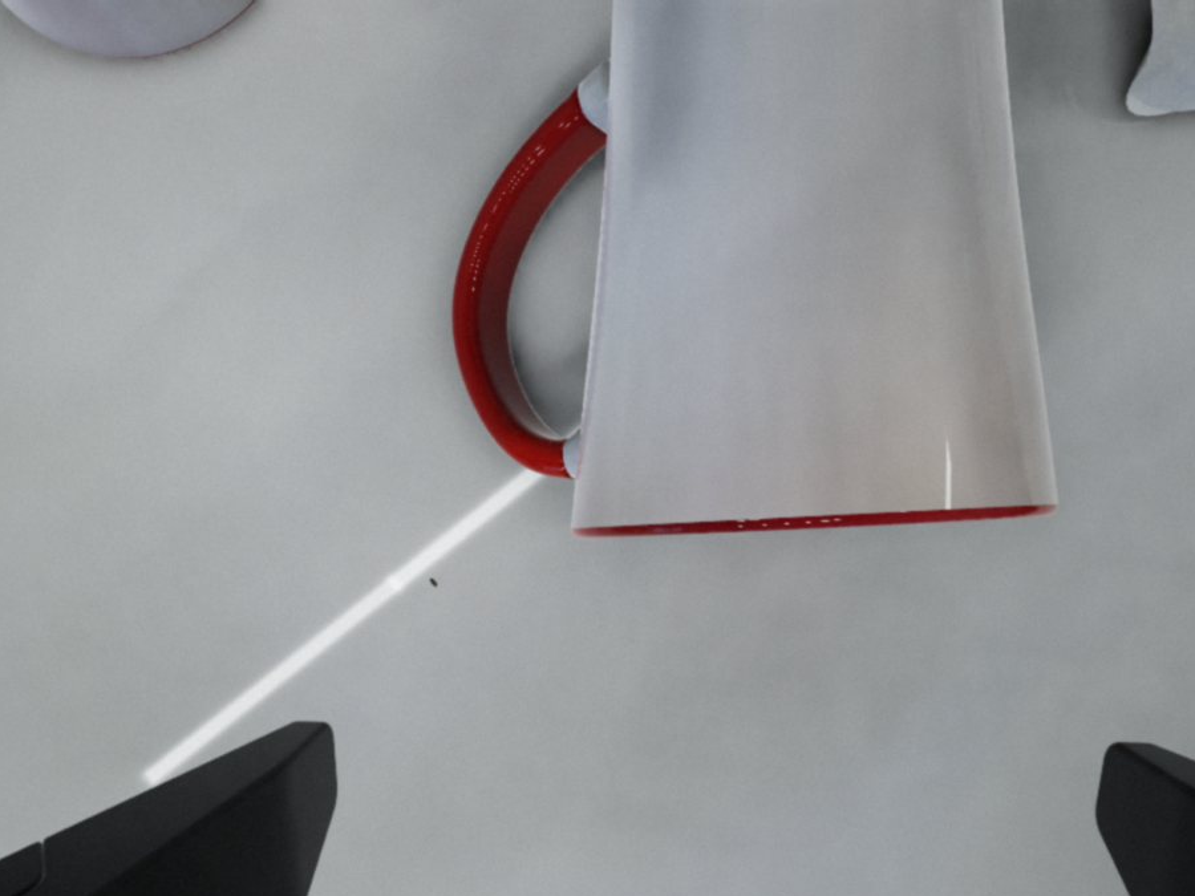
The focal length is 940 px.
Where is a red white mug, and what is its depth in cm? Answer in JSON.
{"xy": [806, 231], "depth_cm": 14.6}
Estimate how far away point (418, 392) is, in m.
0.233
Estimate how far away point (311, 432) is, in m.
0.235
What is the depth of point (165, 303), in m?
0.236
